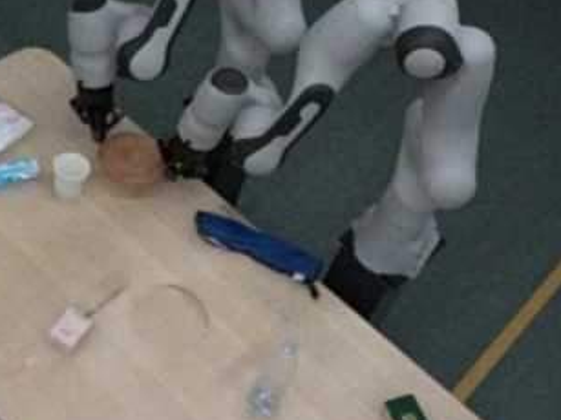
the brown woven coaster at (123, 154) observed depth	208 centimetres.
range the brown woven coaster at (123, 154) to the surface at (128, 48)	33 centimetres.
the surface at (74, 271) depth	193 centimetres.
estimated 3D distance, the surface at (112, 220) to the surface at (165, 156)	17 centimetres.
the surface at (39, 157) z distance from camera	209 centimetres.
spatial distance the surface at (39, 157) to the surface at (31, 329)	43 centimetres.
